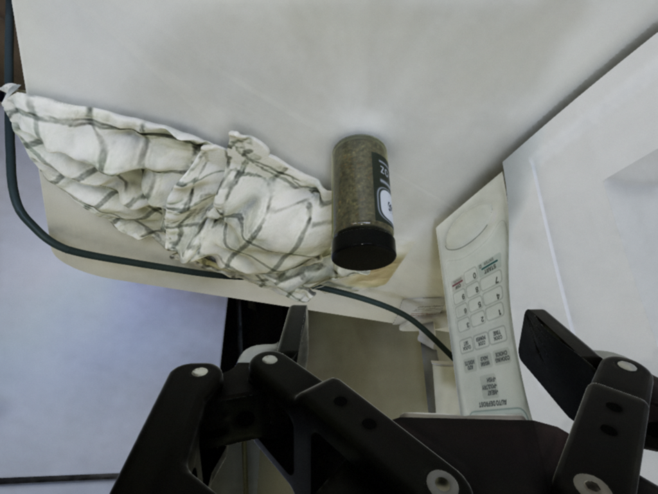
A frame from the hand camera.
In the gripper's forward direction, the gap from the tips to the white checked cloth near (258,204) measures 182 mm.
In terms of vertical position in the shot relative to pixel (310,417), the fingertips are further up.
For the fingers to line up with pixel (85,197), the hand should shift 255 mm to the left.
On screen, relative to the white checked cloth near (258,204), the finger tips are lower.
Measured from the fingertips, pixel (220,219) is 238 mm away.
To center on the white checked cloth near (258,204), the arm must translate left.
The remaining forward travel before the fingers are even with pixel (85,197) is 189 mm.
